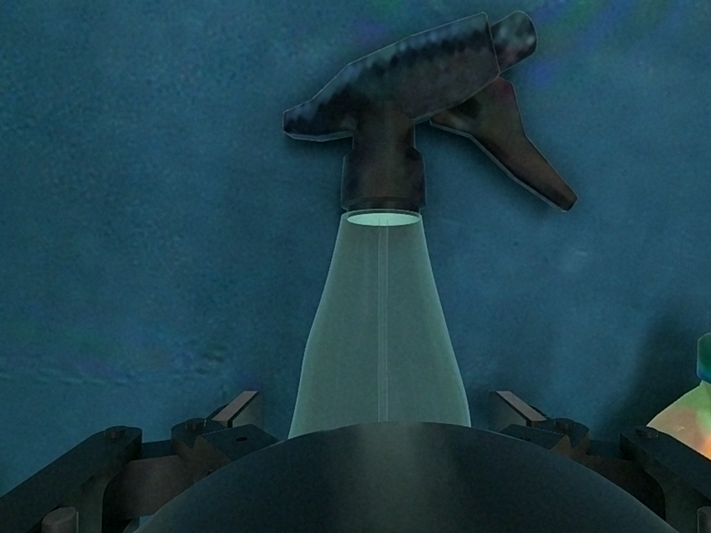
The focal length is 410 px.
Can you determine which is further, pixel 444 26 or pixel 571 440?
pixel 444 26

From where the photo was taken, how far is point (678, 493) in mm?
81

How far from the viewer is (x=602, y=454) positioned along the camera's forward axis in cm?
10.4

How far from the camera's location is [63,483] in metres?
0.082

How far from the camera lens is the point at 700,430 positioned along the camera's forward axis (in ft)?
0.435

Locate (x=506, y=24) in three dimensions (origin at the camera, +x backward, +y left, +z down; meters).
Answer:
(-0.136, -0.051, -0.081)

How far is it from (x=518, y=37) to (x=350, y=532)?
0.510 feet

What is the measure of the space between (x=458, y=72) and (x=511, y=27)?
0.023m

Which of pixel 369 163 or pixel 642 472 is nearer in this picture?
pixel 642 472

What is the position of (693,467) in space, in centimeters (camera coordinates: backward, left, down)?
(-8.5, -7.2, 4.2)

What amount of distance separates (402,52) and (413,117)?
0.83 inches

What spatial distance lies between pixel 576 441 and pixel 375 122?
0.111 meters

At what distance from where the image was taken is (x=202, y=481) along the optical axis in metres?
0.039

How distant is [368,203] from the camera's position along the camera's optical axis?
137 mm

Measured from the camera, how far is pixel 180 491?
107 mm

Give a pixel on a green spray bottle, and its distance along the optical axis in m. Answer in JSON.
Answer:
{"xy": [403, 351], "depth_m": 0.124}

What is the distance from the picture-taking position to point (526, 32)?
0.444 ft

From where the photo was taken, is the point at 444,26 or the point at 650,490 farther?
the point at 444,26
